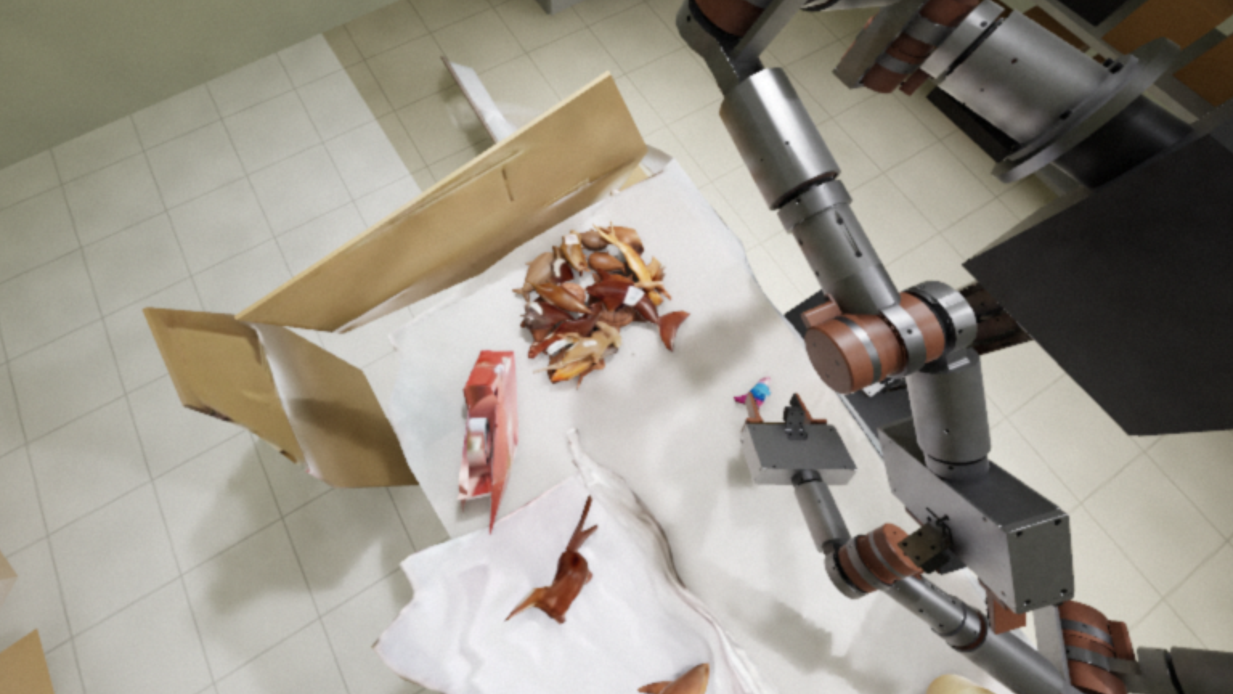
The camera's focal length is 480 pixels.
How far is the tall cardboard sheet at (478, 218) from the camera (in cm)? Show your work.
Real size ≈ 72.9 cm
Edges: (310, 329), (632, 118)
Apparent size = √((632 − 310)² + (329 − 118)²) = 385 px
Distance = focal length × real size ÷ apparent size = 480 × 72.9 ÷ 385 = 90.9 cm
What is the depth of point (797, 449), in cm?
74.2
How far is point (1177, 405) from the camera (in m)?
0.551
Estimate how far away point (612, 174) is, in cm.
115.0
